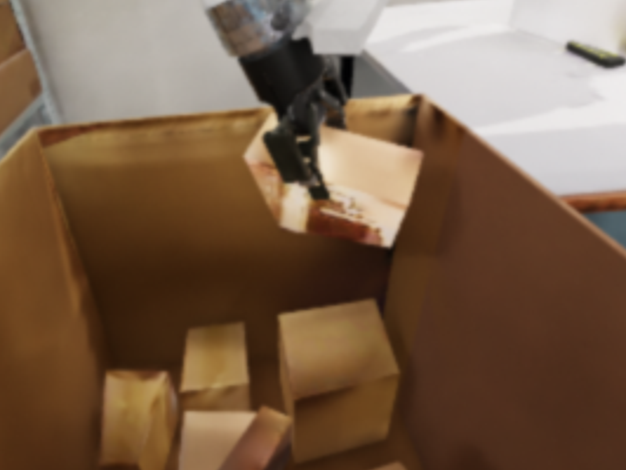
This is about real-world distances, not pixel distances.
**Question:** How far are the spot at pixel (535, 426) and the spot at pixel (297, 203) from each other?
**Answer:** 0.320 meters

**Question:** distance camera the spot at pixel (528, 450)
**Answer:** 0.490 meters

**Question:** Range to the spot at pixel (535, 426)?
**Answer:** 0.474 meters

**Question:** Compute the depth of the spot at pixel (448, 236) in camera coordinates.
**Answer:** 0.601 meters

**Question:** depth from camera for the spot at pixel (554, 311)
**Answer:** 0.431 meters

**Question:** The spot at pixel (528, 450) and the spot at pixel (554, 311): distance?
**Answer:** 0.161 meters

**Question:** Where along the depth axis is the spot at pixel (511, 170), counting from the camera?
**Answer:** 0.464 meters

